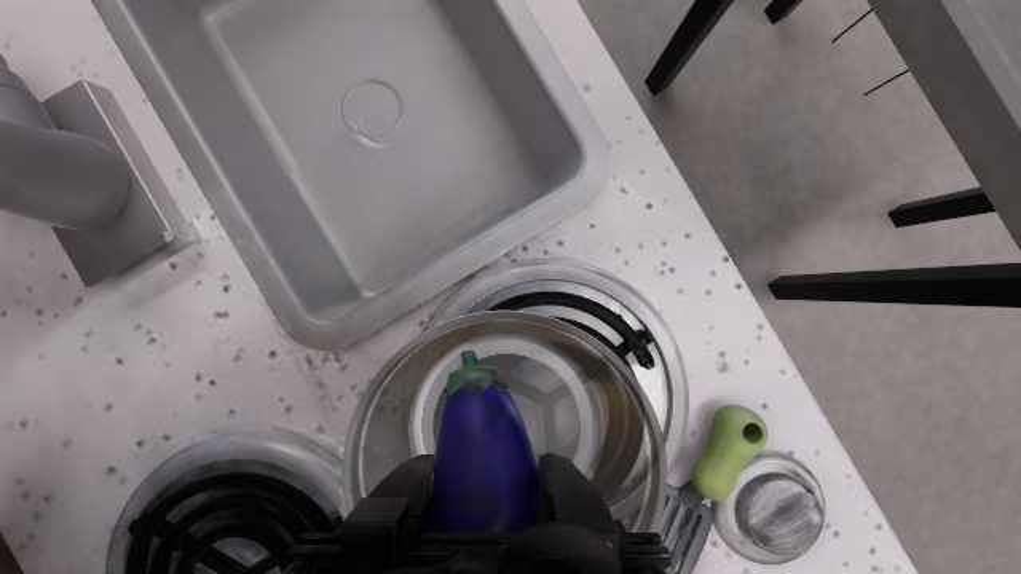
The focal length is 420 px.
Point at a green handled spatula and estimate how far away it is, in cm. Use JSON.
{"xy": [723, 458], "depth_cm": 18.9}
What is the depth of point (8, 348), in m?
0.21
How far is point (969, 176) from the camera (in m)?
0.81
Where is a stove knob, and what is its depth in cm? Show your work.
Pixel: (787, 506)
Edges: (752, 540), (806, 486)
Apparent size = sqrt((806 - 752)**2 + (540 - 486)**2) = 76 px
True size ~ 3.6 cm
Depth = focal length * true size / apparent size = 420 * 3.6 / 76 = 19.9 cm
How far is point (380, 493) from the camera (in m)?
0.12
